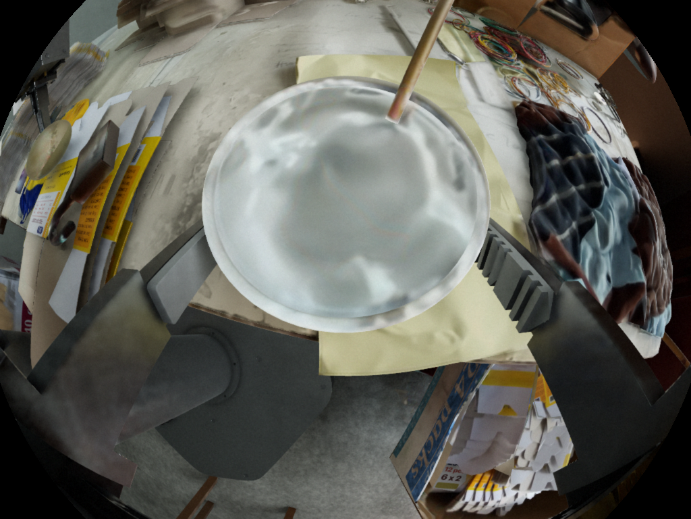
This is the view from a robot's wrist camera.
From the camera's viewpoint, is the point at x=453, y=25 closer in than the wooden stick located at x=407, y=86? Answer: Nope
How far into the scene is the point at x=548, y=442, counting from the camera? Answer in cm. Number only. Answer: 29.4
Looking at this photo, what's the depth of the point at x=465, y=107? Answer in cm. Number only. Answer: 13.0
Now determine: the point at x=464, y=361 or the point at x=281, y=219, which is farther from the camera? Answer: point at x=464, y=361
The wooden stick located at x=407, y=86 is how far from the point at x=453, y=25? Answer in cm. Number only. Answer: 24.6
What's the distance from my viewpoint to the point at x=449, y=149? Answer in cm. Number only. Answer: 5.9
What is the distance between the camera and the point at x=471, y=455? Answer in cm. Number only. Answer: 32.7
Quick check: how far is the point at x=548, y=442 from the point at x=464, y=361? Answer in cm. Number only. Answer: 52.3
